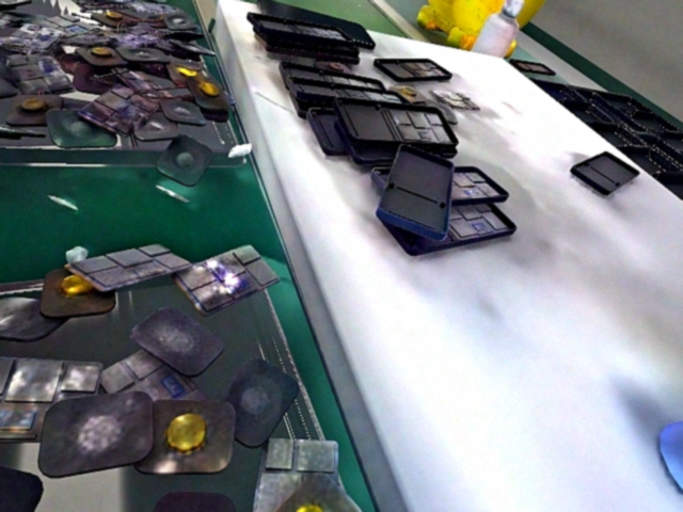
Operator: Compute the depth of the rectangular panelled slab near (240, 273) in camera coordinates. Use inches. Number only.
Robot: 12.4
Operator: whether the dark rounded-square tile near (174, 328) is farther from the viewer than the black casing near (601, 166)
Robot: no
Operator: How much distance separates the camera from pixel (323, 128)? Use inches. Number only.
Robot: 15.6
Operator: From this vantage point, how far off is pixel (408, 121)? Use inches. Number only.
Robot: 16.7
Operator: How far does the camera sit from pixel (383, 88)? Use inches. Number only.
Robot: 20.3
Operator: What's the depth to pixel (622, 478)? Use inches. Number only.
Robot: 9.5
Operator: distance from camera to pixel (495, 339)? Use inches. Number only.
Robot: 11.3
